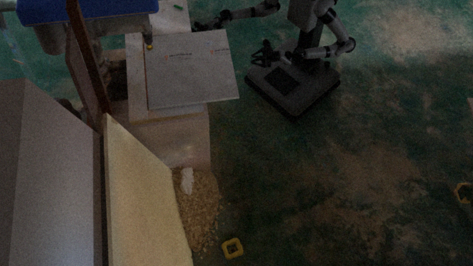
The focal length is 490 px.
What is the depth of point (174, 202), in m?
2.799
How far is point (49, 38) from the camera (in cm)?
224.8
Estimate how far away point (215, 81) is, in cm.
246.2
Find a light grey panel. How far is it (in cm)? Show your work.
Location: (204, 68)
Opposite edges: (146, 73), (232, 63)
Size in the image = sqrt((232 - 146)^2 + (73 - 63)^2) = 87 px
Physical size ≈ 43.9 cm
Distance = focal length * physical size / size in the image = 490 * 43.9 / 87 = 247.3 cm
